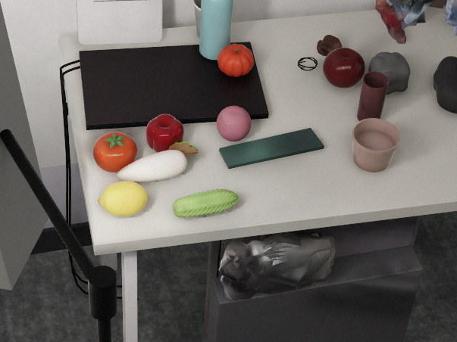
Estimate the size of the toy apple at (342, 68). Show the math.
Physical size ≈ 8.7 cm
Edges: (322, 68), (365, 68)
Size in pixels = 365 - 322 = 43 px
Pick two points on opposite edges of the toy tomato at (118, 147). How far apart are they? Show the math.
Physical size ≈ 8.2 cm
Edges: (96, 163), (132, 139)
Size in pixels = sqrt((132 - 96)^2 + (163 - 139)^2) = 43 px
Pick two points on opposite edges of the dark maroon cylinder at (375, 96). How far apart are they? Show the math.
Physical size ≈ 4.9 cm
Edges: (360, 95), (384, 98)
Size in pixels = sqrt((384 - 360)^2 + (98 - 95)^2) = 24 px
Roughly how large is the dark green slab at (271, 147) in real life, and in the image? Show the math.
Physical size ≈ 19.8 cm
Edges: (223, 158), (318, 137)
Size in pixels = sqrt((318 - 223)^2 + (158 - 137)^2) = 97 px
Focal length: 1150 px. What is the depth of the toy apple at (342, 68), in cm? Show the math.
Depth = focal length * physical size / size in pixels = 1150 * 8.7 / 43 = 232.7 cm
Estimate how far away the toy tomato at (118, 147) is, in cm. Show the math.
Depth = focal length * physical size / size in pixels = 1150 * 8.2 / 43 = 219.3 cm
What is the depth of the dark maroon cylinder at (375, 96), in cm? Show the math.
Depth = focal length * physical size / size in pixels = 1150 * 4.9 / 24 = 234.8 cm
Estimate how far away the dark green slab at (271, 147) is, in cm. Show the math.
Depth = focal length * physical size / size in pixels = 1150 * 19.8 / 97 = 234.7 cm
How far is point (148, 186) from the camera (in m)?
2.17
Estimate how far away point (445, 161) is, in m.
2.26
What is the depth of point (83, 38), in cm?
242.7
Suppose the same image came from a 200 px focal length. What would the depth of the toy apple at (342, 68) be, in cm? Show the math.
Depth = focal length * physical size / size in pixels = 200 * 8.7 / 43 = 40.5 cm
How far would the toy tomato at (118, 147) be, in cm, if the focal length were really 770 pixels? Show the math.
Depth = focal length * physical size / size in pixels = 770 * 8.2 / 43 = 146.8 cm
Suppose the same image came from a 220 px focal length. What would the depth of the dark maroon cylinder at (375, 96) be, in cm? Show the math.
Depth = focal length * physical size / size in pixels = 220 * 4.9 / 24 = 44.9 cm
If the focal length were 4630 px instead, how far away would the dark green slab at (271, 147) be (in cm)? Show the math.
Depth = focal length * physical size / size in pixels = 4630 * 19.8 / 97 = 945.1 cm
